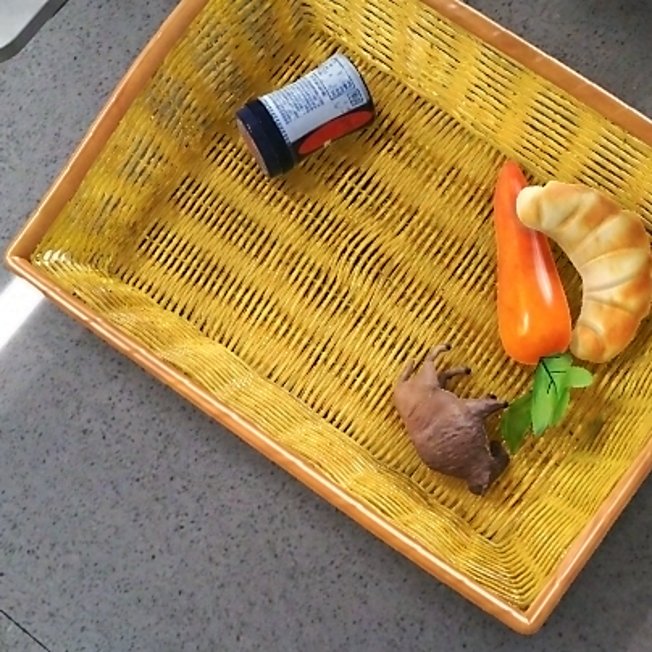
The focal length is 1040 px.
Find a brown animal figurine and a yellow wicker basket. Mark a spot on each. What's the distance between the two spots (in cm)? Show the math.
Brown animal figurine: at (460, 452), depth ≈ 59.6 cm
Yellow wicker basket: at (554, 554), depth ≈ 56.6 cm
Gap in the image plane ≈ 7.4 cm
Depth gap = 59.6 - 56.6 = 3.0 cm
Distance = √(gap in the image plane² + depth gap²) = √(7.4² + 3.0²) = 8.0 cm
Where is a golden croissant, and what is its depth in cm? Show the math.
Location: (567, 212)
Opposite edges: (566, 184), (628, 343)
Apparent span = √((628 - 566)² + (343 - 184)²) = 171 px
True span ≈ 10.1 cm
Distance = focal length · true span / apparent span = 1040 · 10.1 / 171 = 61.4 cm
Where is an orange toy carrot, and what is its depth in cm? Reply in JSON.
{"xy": [528, 255], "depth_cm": 61.5}
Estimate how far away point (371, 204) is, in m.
0.671
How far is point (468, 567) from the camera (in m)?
0.574
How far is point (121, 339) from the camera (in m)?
0.588
